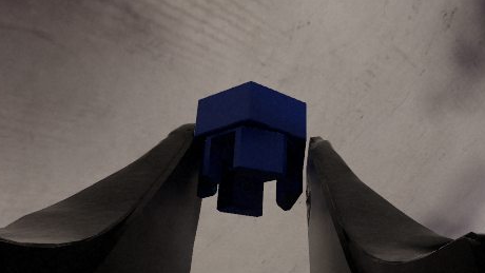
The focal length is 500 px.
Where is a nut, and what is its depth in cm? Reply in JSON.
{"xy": [255, 131], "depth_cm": 12.3}
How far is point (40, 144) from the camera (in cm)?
19.7
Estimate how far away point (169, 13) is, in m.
0.192
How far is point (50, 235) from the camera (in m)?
0.067
